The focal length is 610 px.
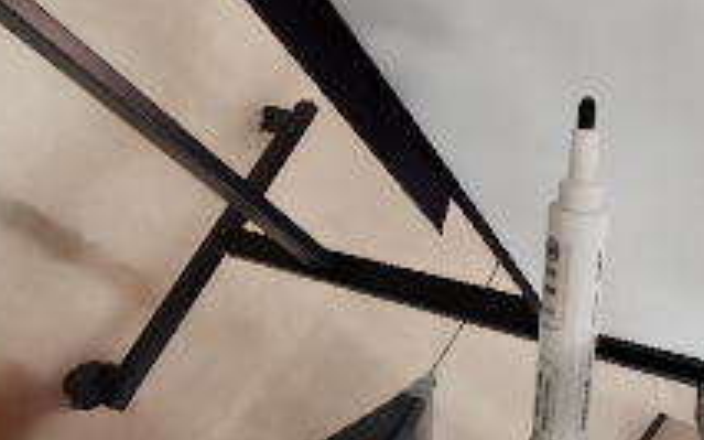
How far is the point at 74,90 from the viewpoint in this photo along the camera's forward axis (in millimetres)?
940

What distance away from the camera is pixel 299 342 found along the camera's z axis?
1.25 meters

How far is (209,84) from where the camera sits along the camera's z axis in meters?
1.06

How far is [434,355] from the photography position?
5.085 ft

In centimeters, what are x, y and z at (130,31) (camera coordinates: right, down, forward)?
(-27.2, -26.3, 97.3)

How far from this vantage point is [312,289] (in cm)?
125.3

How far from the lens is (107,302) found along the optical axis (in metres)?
1.00

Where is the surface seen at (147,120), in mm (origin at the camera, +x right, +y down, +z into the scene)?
(-168, -94, 652)

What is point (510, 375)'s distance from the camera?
6.017ft

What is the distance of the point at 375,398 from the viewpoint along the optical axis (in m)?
1.42

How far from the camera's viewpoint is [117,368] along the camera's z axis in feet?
3.15
